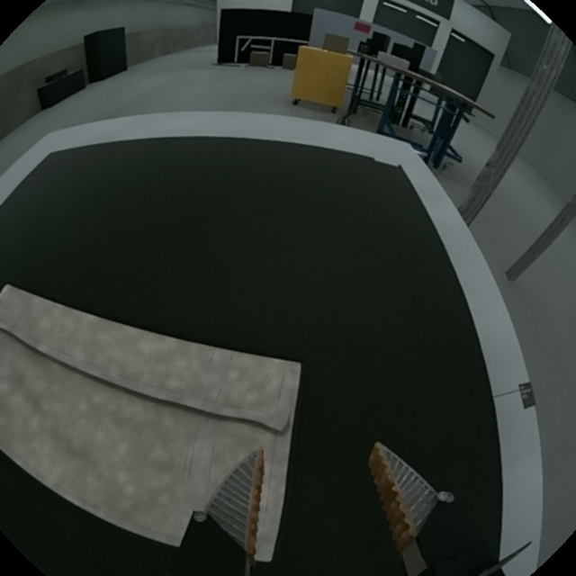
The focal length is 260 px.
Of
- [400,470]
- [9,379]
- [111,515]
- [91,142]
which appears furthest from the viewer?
[91,142]

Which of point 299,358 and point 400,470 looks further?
point 299,358

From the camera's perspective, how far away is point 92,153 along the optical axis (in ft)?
1.472

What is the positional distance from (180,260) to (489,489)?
489 mm

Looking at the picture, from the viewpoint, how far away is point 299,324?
0.915 ft

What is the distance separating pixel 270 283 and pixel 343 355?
0.116 m

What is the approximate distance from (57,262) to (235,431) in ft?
1.123

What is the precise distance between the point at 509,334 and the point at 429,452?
11.10 inches

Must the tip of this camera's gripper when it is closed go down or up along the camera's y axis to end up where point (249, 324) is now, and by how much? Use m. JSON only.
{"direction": "up", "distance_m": 0.043}

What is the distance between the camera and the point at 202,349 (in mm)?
237

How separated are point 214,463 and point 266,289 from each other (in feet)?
0.638

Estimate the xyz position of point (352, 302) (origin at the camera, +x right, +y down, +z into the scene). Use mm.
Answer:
(77, 18, 305)

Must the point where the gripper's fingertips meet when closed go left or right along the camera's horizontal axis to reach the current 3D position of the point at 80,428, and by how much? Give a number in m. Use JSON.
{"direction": "left", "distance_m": 0.215}

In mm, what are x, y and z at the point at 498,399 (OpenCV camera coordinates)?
(303, 160, 263)

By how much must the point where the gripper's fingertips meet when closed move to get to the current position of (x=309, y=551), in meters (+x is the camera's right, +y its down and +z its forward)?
(0.004, 0.155, 0.049)

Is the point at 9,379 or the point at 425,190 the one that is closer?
the point at 9,379

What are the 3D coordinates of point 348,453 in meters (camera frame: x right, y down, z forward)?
(0.058, 0.157, 0.207)

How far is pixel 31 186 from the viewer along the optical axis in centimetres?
36.6

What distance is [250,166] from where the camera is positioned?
17.68 inches

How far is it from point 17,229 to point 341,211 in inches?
24.24

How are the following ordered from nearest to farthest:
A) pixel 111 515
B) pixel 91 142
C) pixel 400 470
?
pixel 400 470, pixel 111 515, pixel 91 142

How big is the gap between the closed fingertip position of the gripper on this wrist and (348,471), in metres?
0.141

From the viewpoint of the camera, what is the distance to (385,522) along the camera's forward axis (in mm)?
165

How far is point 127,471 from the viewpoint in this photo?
0.160 m

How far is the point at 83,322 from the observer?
0.741ft

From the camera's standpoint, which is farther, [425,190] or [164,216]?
[425,190]

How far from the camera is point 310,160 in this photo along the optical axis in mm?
492
